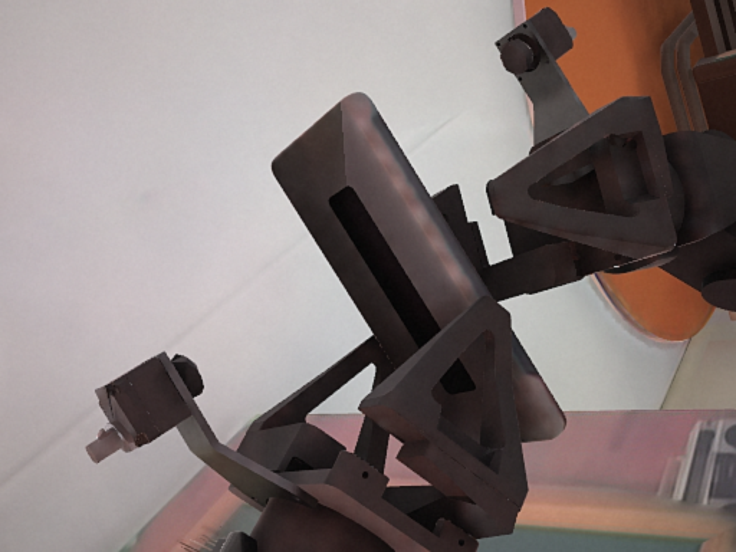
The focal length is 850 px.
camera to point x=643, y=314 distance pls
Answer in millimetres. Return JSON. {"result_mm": 1842}
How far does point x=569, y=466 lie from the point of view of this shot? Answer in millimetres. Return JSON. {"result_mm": 652}
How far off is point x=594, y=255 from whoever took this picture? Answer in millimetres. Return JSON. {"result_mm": 422}
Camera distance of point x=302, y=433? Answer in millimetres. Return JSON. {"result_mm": 332}
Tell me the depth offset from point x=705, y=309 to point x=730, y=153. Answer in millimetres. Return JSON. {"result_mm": -1722}
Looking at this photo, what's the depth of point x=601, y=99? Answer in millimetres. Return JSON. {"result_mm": 1796}
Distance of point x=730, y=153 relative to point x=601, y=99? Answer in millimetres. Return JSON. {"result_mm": 1416}
